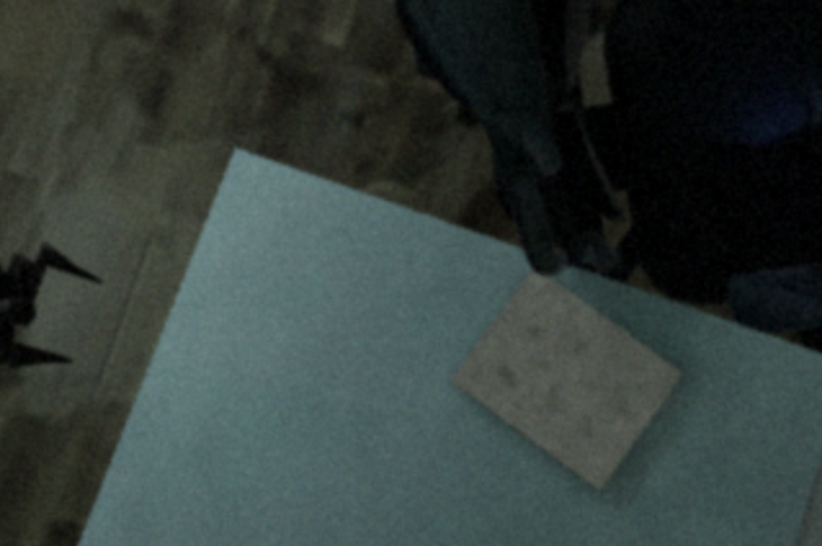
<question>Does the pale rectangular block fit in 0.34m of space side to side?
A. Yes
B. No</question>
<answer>A</answer>
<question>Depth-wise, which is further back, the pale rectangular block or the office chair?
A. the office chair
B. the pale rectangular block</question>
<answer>A</answer>
